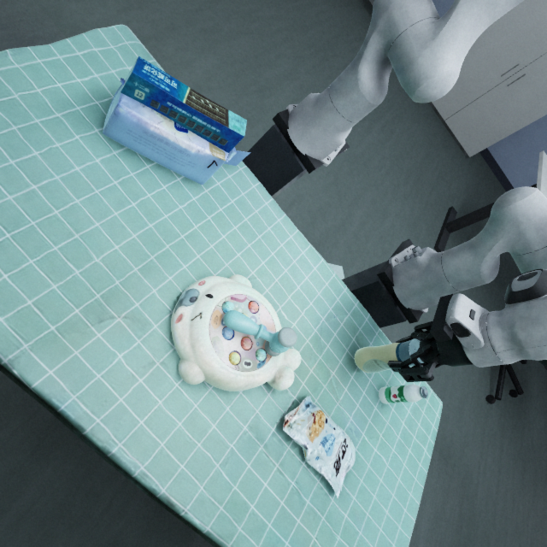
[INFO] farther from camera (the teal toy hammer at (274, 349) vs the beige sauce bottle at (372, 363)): the beige sauce bottle
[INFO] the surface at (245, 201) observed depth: 0.833 metres
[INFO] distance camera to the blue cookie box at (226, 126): 0.658 metres
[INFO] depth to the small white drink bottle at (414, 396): 0.814 metres
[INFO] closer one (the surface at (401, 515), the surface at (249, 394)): the surface at (249, 394)
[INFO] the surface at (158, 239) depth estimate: 0.678 metres
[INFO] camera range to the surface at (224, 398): 0.656 metres
